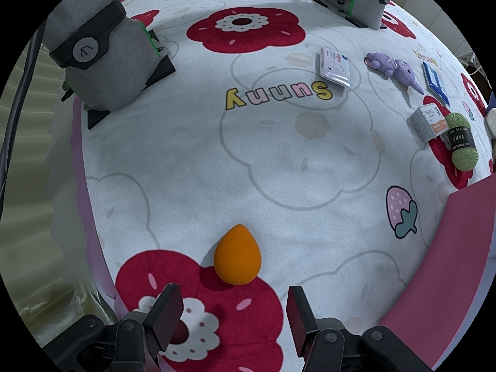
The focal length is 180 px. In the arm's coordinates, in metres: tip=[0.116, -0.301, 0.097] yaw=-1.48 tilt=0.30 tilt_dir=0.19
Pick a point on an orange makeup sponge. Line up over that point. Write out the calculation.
Orange makeup sponge: pixel (231, 263)
Spot straight below the gripper: (238, 279)
Gap right in the picture ≈ -0.006 m
Gap up in the picture ≈ 0.014 m
Picture right, in the arm's axes = (cos(yaw), sin(yaw)) = (cos(-1.48), sin(-1.48)) = (0.091, -0.996)
Picture up, in the arm's axes = (-sin(yaw), cos(yaw)) = (0.996, 0.091)
Move = gap right · picture right + gap up · picture up = -0.006 · (0.091, -0.996) + 0.014 · (0.996, 0.091) = (0.013, 0.007) m
Target = tip + move = (0.116, -0.301) + (0.013, 0.007) = (0.129, -0.294) m
Distance to move = √(0.013² + 0.007²) = 0.015 m
Lined up before the move (within 0.02 m)? 0.015 < 0.02, so yes
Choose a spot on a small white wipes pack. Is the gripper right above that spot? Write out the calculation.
Small white wipes pack: pixel (331, 71)
Spot straight below the gripper: (238, 279)
Gap right in the picture ≈ 0.122 m
Gap up in the picture ≈ 0.242 m
Picture right, in the arm's axes = (cos(yaw), sin(yaw)) = (cos(-1.48), sin(-1.48)) = (0.091, -0.996)
Picture up, in the arm's axes = (-sin(yaw), cos(yaw)) = (0.996, 0.091)
Move = gap right · picture right + gap up · picture up = 0.122 · (0.091, -0.996) + 0.242 · (0.996, 0.091) = (0.252, -0.099) m
Target = tip + move = (0.116, -0.301) + (0.252, -0.099) = (0.368, -0.400) m
Distance to move = √(0.252² + (-0.099)²) = 0.271 m
Lined up (within 0.02 m)? 0.271 ≥ 0.02, so no
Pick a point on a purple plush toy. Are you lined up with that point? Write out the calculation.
Purple plush toy: pixel (384, 61)
Spot straight below the gripper: (238, 279)
Gap right in the picture ≈ 0.259 m
Gap up in the picture ≈ 0.314 m
Picture right, in the arm's axes = (cos(yaw), sin(yaw)) = (cos(-1.48), sin(-1.48)) = (0.091, -0.996)
Picture up, in the arm's axes = (-sin(yaw), cos(yaw)) = (0.996, 0.091)
Move = gap right · picture right + gap up · picture up = 0.259 · (0.091, -0.996) + 0.314 · (0.996, 0.091) = (0.336, -0.229) m
Target = tip + move = (0.116, -0.301) + (0.336, -0.229) = (0.452, -0.530) m
Distance to move = √(0.336² + (-0.229)²) = 0.407 m
Lined up (within 0.02 m)? 0.407 ≥ 0.02, so no
